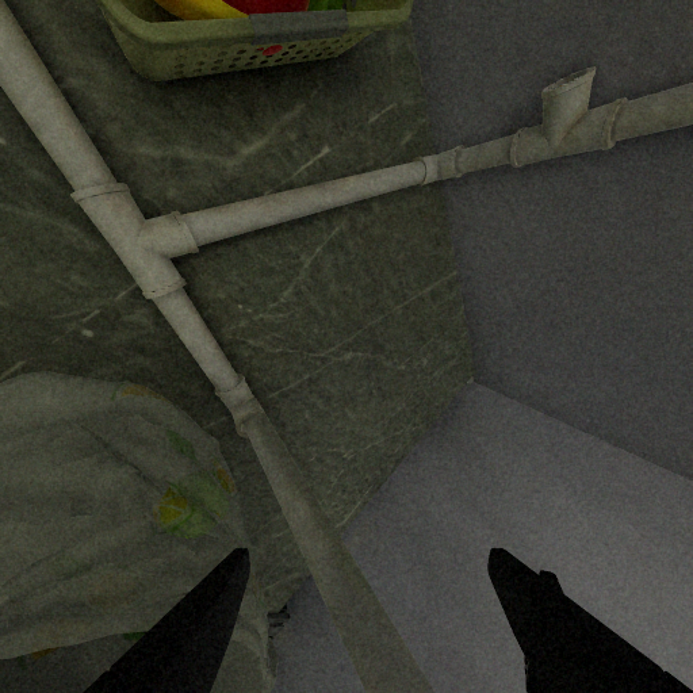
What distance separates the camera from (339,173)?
0.283 m

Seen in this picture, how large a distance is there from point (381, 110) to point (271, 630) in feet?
2.998

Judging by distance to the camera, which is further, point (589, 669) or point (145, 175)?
point (145, 175)

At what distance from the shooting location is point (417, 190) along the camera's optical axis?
1.167 ft

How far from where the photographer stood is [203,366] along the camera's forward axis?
24.5 cm

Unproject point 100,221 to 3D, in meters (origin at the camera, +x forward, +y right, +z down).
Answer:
(0.171, -0.169, -0.086)

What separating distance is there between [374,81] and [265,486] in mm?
536

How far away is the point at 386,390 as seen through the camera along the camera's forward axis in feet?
1.551

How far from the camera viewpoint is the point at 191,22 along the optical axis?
0.424 feet

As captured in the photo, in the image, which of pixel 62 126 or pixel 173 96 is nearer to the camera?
pixel 62 126

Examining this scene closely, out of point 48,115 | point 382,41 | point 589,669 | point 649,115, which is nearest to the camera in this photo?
point 589,669

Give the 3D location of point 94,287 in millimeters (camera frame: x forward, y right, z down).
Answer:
(200, -203, -47)

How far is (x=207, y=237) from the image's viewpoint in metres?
0.210

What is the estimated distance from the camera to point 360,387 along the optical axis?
1.402 feet

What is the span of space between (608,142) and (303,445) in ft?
1.559

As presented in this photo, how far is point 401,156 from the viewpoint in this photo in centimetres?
32.2

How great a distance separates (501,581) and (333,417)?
13.70 inches
